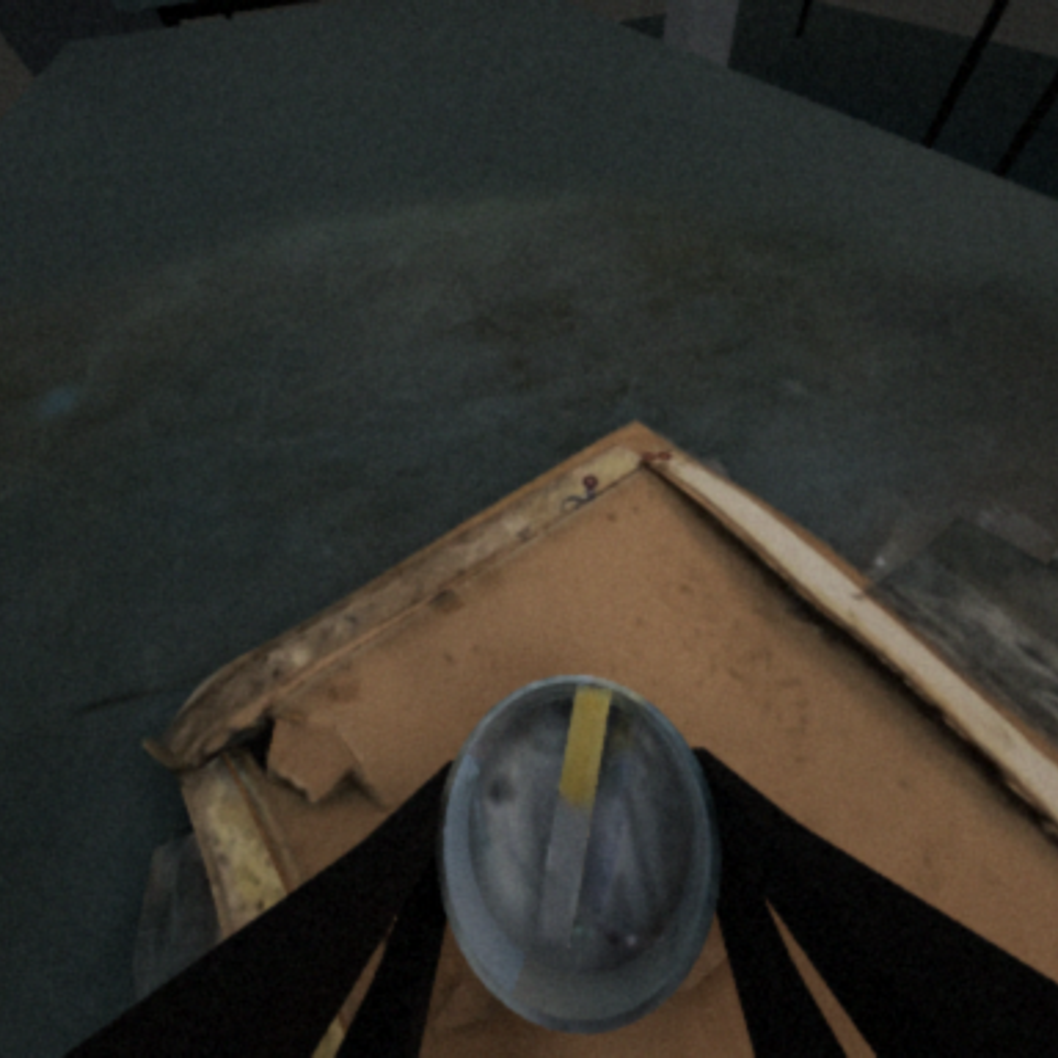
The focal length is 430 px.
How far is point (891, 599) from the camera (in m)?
0.165
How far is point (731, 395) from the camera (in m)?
0.243
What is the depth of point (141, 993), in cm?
11.7
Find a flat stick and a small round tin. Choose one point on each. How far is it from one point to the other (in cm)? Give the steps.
Flat stick: at (579, 756), depth ≈ 9.1 cm
Small round tin: at (624, 954), depth ≈ 8.4 cm
Offset in the image plane ≈ 3.6 cm
Depth offset = 9.1 − 8.4 = 0.7 cm
Distance = √(offset in the image plane² + depth offset²) = √(3.6² + 0.7²) = 3.7 cm
